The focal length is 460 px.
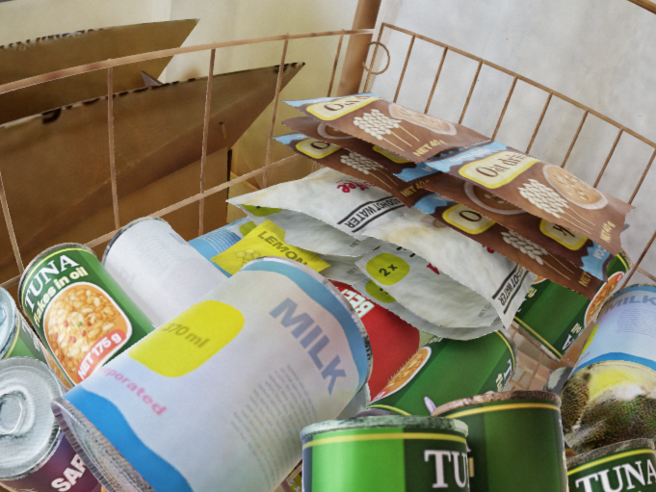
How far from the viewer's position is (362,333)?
0.568ft

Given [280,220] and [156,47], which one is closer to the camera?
[280,220]

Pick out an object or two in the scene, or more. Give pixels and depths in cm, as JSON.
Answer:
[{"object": "brown drink packet", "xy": [380, 131], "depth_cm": 27.0}, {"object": "milk can", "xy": [209, 387], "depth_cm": 12.9}]

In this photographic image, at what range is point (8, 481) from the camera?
0.426ft

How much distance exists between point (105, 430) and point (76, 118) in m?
0.329

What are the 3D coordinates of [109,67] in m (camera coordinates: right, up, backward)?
(-0.107, 0.085, -0.196)

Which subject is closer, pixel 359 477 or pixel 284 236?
pixel 359 477

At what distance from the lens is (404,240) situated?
0.736 feet

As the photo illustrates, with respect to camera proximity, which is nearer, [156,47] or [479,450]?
[479,450]

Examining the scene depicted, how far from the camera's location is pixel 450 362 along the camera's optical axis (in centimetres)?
21.5

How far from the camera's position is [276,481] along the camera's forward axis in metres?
0.139

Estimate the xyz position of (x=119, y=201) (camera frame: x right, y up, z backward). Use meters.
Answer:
(-0.235, 0.049, -0.485)

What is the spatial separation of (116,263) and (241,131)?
15.47 inches

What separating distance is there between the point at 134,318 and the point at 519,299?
0.190m

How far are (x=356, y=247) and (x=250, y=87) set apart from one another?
0.289m

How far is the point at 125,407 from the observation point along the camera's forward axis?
0.379 ft

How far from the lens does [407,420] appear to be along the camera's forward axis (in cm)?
11.7

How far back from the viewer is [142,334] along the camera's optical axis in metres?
0.187
